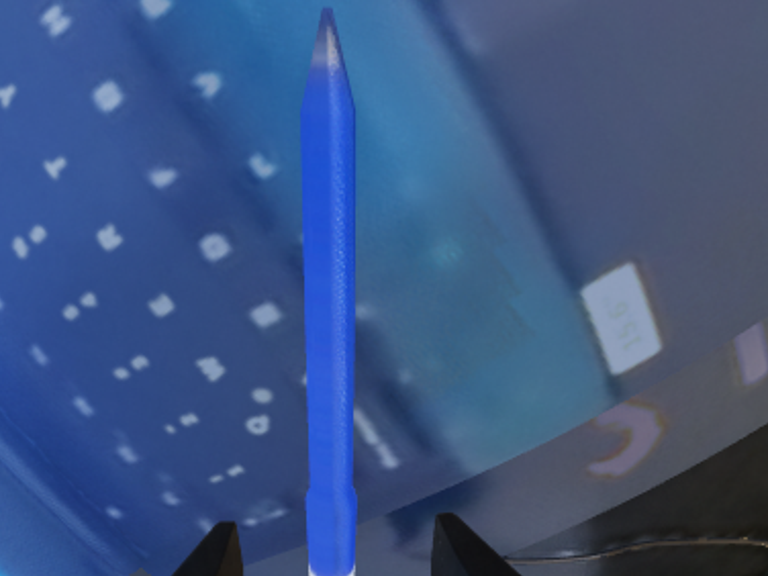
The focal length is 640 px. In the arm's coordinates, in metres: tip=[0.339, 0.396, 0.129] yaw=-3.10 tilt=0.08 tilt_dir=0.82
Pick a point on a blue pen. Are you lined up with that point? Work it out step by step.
Blue pen: pixel (325, 240)
Spot straight below the gripper: (339, 431)
Error right in the picture ≈ -0.001 m
Error up in the picture ≈ 0.043 m
Picture right, in the arm's axes = (cos(yaw), sin(yaw)) = (cos(-3.10), sin(-3.10)) = (-0.999, -0.042)
Picture up, in the arm's axes = (-sin(yaw), cos(yaw)) = (0.042, -0.999)
Move = error right × picture right + error up × picture up = -0.001 × (-0.999, -0.042) + 0.043 × (0.042, -0.999) = (0.003, -0.043) m
Goal = tip + move = (0.339, 0.396) + (0.003, -0.043) = (0.342, 0.353) m
Length of the move = √(0.003² + (-0.043)²) = 0.043 m
Lined up (within 0.02 m)? 0.043 ≥ 0.02, so no
